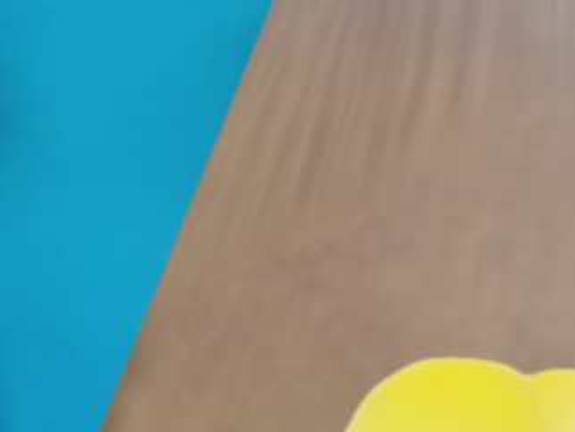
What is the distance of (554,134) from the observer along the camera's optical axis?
0.333 m

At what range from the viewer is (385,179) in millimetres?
321

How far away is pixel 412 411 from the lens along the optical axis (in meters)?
0.192

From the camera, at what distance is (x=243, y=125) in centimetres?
34.2

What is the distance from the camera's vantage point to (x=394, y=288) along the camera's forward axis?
0.288 m

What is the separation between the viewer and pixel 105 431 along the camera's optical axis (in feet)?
0.848

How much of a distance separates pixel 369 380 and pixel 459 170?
7.5 centimetres

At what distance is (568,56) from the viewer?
0.363m

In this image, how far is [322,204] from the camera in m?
0.314

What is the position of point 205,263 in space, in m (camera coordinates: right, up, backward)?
(-0.017, -0.010, -0.298)

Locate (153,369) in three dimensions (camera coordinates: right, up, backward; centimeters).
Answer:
(-2.6, -3.0, -27.1)

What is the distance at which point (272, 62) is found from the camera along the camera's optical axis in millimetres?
366

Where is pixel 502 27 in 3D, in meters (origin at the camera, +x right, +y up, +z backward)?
(0.058, 0.051, -0.376)
